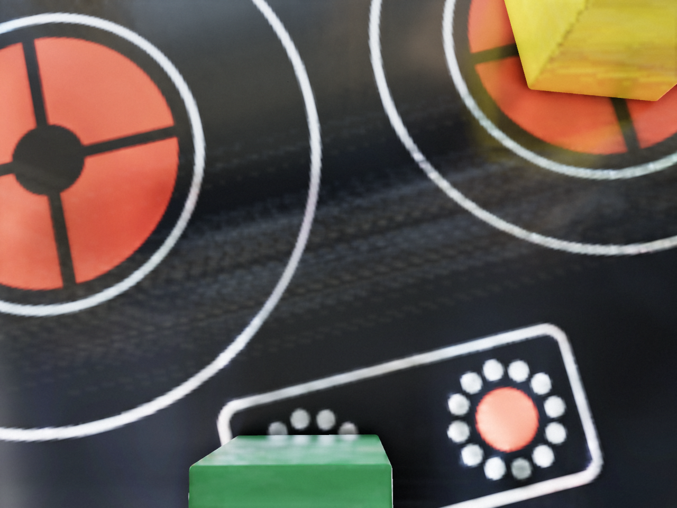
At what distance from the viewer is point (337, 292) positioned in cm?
13.1

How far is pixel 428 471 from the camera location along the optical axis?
0.12 metres

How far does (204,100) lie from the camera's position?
0.450 ft

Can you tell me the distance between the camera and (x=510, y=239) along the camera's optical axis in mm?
132

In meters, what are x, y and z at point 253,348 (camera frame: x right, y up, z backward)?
(-0.016, -0.018, -0.129)

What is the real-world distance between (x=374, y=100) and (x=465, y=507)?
0.258 feet

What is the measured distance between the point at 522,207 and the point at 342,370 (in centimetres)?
4.7

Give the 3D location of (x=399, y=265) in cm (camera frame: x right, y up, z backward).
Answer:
(1.2, -0.2, -13.1)

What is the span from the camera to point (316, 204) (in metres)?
0.13

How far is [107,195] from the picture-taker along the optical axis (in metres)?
0.13

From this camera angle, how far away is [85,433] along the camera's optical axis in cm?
12.7

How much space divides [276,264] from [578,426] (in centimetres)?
6.3

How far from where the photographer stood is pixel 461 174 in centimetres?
13.4

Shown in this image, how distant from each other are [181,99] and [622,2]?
0.268 feet

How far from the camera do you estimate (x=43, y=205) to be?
0.440 feet

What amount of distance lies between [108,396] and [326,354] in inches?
1.63

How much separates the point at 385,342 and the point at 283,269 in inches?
0.94

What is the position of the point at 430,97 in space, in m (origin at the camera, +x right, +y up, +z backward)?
(0.018, 0.031, -0.137)
